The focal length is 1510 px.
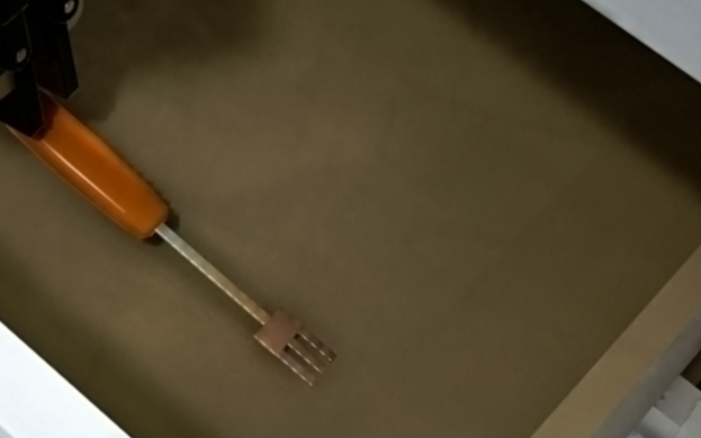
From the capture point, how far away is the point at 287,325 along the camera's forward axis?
1.757ft

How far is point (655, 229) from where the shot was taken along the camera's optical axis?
58.8 cm

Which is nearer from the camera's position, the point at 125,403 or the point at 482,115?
the point at 125,403

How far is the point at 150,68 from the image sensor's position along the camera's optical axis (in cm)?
60.1

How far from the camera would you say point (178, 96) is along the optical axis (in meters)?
0.595

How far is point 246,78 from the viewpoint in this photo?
60.4cm

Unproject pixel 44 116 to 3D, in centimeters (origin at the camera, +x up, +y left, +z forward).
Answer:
(3.6, 10.9, 53.3)

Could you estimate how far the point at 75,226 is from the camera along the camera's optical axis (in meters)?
0.556

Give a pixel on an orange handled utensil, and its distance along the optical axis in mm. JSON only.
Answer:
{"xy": [119, 195], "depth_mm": 531}

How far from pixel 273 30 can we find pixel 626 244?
6.56 inches

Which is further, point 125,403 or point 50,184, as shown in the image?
point 50,184

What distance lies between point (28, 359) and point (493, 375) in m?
0.220

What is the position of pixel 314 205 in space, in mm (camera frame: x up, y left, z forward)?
(5, 14, 574)

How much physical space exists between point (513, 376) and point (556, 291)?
4.1 cm

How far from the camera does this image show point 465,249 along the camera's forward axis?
0.571m

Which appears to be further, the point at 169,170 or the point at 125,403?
the point at 169,170

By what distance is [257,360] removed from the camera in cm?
53.4

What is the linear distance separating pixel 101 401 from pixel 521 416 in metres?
0.147
